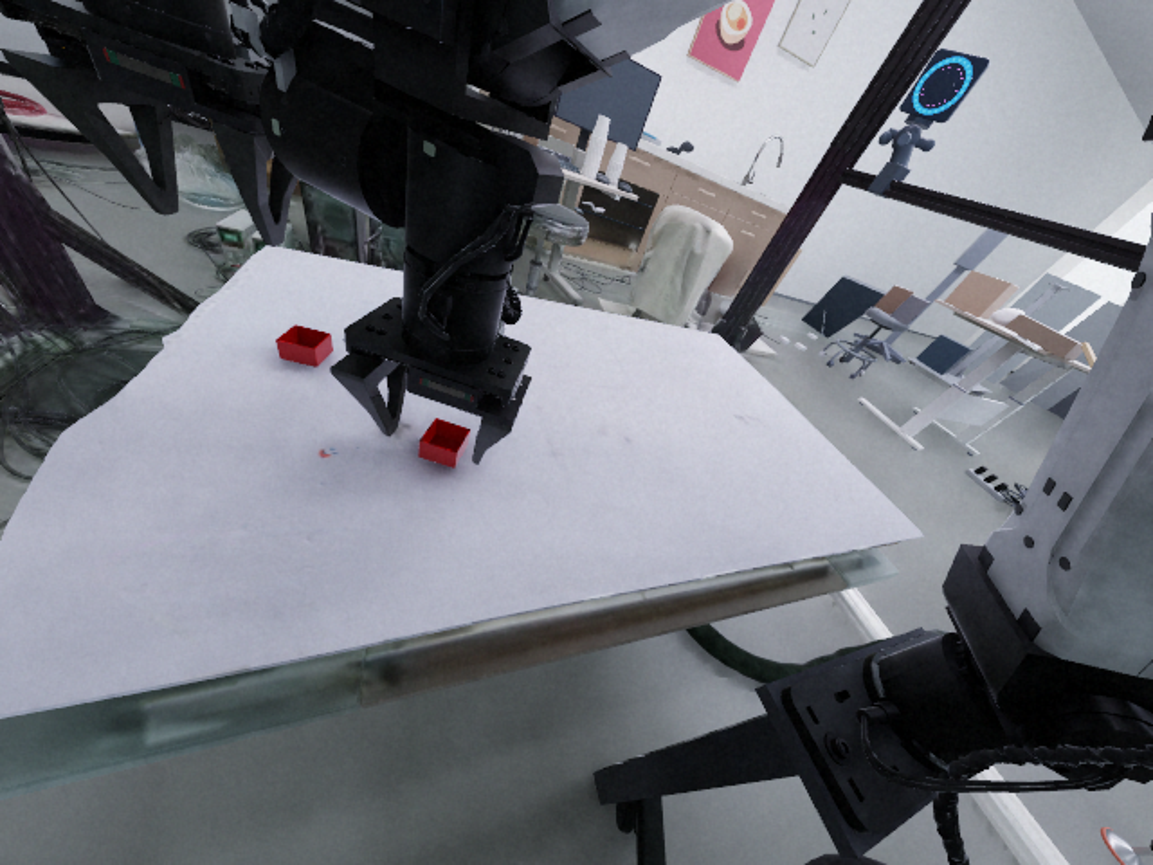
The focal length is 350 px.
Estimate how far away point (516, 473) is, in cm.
31.6
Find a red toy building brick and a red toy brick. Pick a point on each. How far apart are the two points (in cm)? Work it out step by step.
Red toy building brick: at (316, 350), depth ≈ 32.1 cm
Red toy brick: at (445, 442), depth ≈ 31.1 cm
Difference across the image ≈ 14.7 cm
Depth difference = 32.1 - 31.1 = 1.0 cm
Total distance = √(difference across the image² + depth difference²) = √(14.7² + 1.0²) = 14.7 cm
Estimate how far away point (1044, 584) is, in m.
0.16
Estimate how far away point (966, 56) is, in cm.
90.1
